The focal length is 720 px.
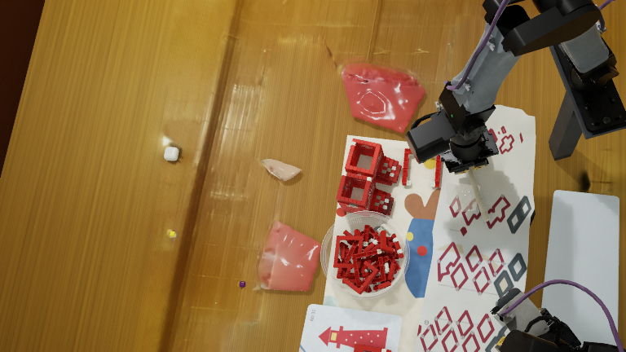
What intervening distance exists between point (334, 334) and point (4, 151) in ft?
3.621

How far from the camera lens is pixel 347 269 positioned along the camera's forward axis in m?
1.372

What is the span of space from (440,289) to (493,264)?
0.362 feet

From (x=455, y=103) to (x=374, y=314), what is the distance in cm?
45.7

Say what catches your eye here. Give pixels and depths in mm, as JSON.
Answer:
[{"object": "small white plastic mallet", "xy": [470, 172], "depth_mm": 1393}, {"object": "pale wedge-shaped fragment", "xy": [277, 165], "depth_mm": 1767}, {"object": "large red block box", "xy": [381, 200], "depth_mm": 1417}]

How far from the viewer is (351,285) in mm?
1359

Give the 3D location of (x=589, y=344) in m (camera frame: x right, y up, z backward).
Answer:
(0.369, -0.224, -0.962)

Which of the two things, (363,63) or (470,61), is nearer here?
(470,61)

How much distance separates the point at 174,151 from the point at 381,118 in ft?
1.740

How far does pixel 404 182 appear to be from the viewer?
4.680 ft

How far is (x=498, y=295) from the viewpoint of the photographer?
4.401 feet

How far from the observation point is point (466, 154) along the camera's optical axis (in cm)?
128.6

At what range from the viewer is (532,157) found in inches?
55.41

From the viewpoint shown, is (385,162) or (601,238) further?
(601,238)

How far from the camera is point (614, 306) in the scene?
60.63 inches

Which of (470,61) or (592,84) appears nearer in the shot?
(470,61)

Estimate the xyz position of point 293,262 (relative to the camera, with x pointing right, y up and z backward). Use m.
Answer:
(-0.047, -0.202, -1.682)

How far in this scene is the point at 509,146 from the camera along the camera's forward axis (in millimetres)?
1423
